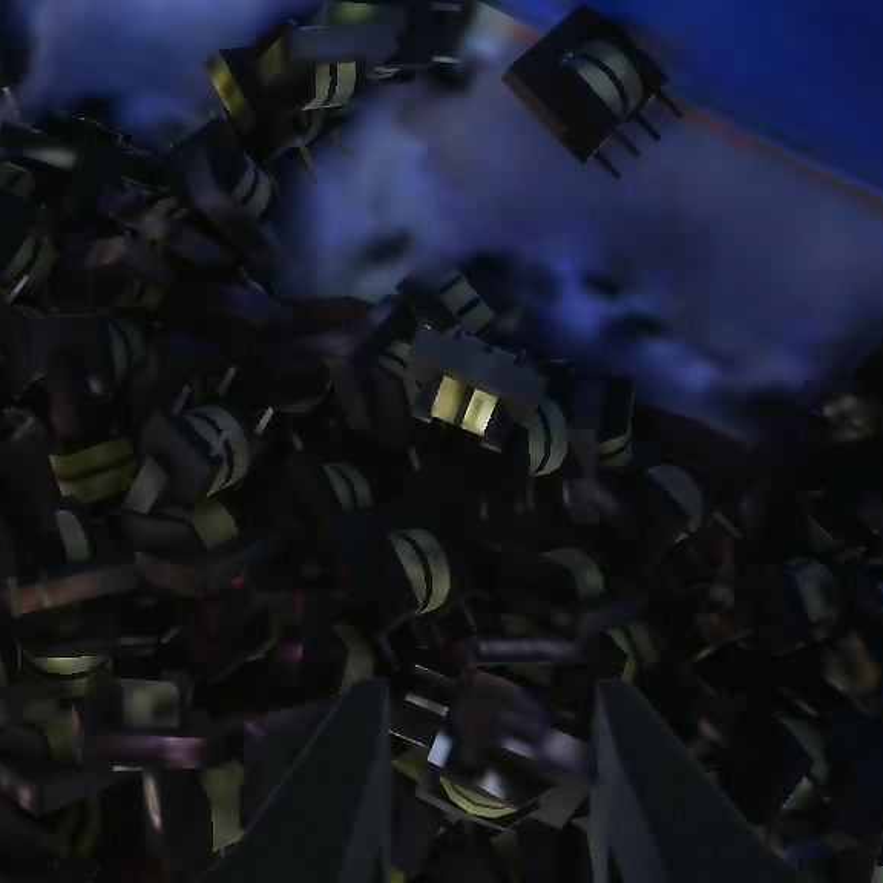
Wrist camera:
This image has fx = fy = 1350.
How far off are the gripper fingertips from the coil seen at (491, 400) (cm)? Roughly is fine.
4 cm

